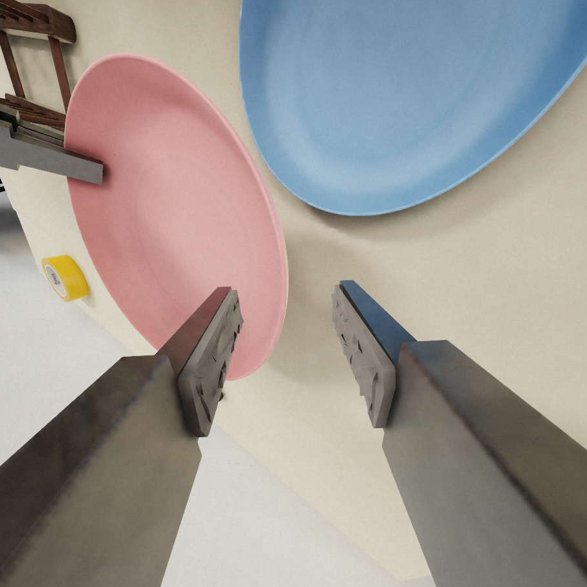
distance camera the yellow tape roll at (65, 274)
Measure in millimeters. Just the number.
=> 495
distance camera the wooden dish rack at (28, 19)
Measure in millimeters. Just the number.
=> 252
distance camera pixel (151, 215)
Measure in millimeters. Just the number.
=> 163
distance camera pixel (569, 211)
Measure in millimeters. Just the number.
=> 133
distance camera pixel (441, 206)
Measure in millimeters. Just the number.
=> 160
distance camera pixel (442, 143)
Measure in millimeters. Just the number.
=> 143
